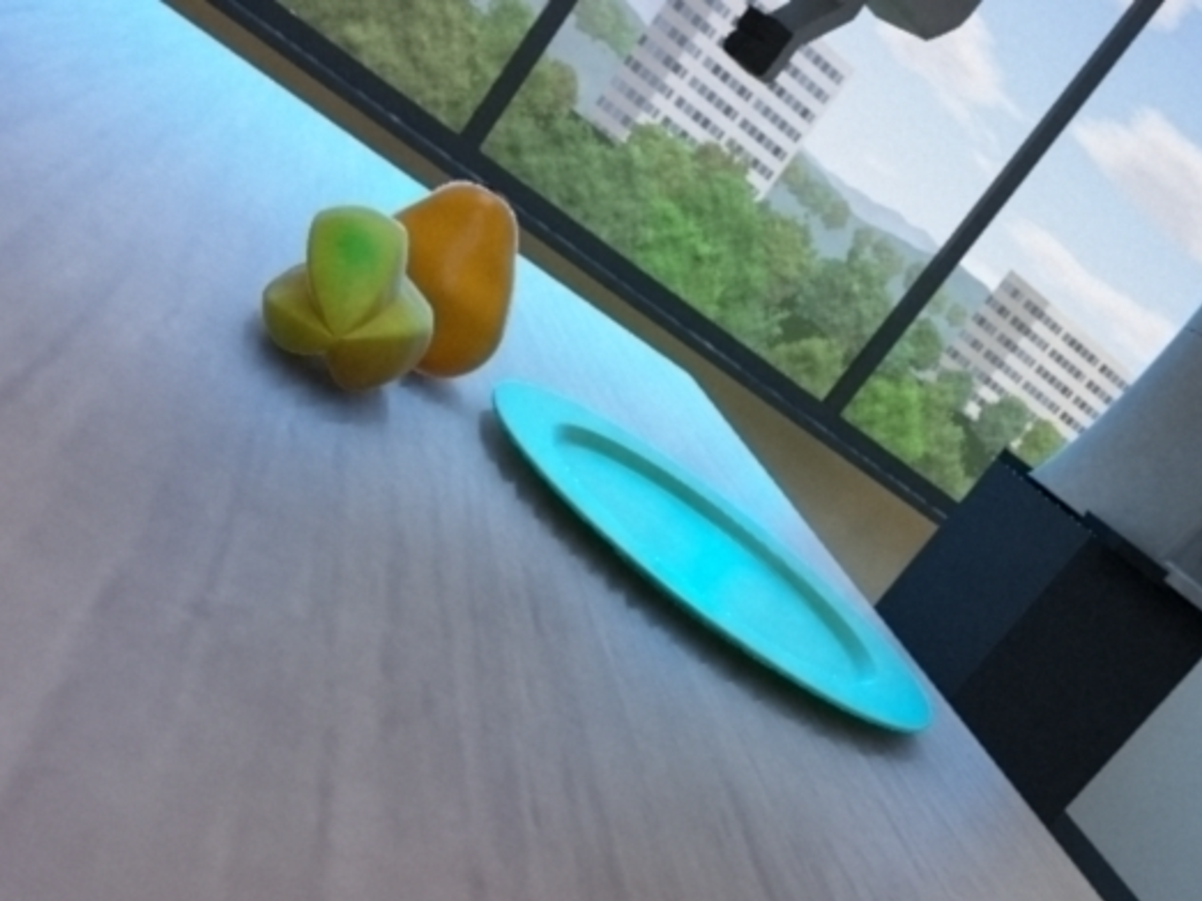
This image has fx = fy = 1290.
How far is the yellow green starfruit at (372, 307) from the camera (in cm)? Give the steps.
Real span: about 5.3 cm
Edge pixels: (306, 261), (428, 346)
Span in the image = sqrt((428 - 306)^2 + (346 - 261)^2) = 149 px
Distance = focal length * real span / span in the image = 1290 * 5.3 / 149 = 45.9 cm
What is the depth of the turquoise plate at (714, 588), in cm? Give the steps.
Real span: about 23.7 cm
Edge pixels: (495, 386), (925, 730)
Span in the image = sqrt((925 - 495)^2 + (730 - 386)^2) = 551 px
Distance = focal length * real span / span in the image = 1290 * 23.7 / 551 = 55.5 cm
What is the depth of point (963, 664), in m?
0.853
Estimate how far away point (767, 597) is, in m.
0.611
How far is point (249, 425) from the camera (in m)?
0.375
